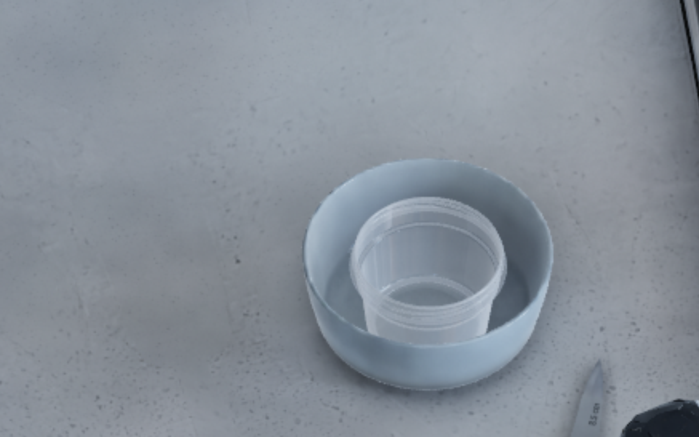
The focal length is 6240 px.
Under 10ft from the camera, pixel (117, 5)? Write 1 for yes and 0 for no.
0
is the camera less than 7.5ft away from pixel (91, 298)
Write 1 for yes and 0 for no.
0
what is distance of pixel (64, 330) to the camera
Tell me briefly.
It's about 14.6ft away.
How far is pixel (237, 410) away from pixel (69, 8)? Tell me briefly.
roughly 1.3ft
